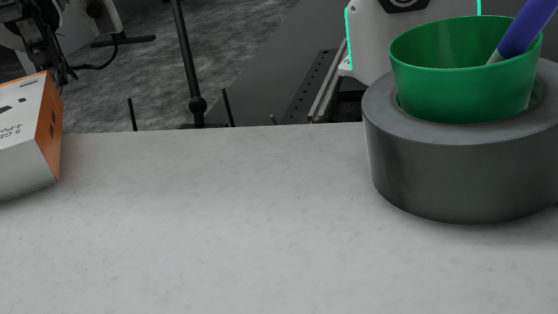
Q1. How far back from the lens is the spot at (313, 96)?
[a] 0.676 meters
[b] 0.471 meters
A1. a

Q2. What's the distance from my viewpoint to the spot at (273, 75)?
[a] 0.811 meters
[b] 0.190 meters
[c] 0.500 meters
[d] 0.308 meters
A2. a

Q3. Length of the straight line joining the spot at (70, 302) and the spot at (313, 96)?
[a] 0.654 meters
[b] 0.467 meters
A3. b

Q4. depth from camera for the spot at (70, 302)
[a] 0.137 meters
[b] 0.069 meters
[c] 0.035 meters
[d] 0.271 meters
A4. d

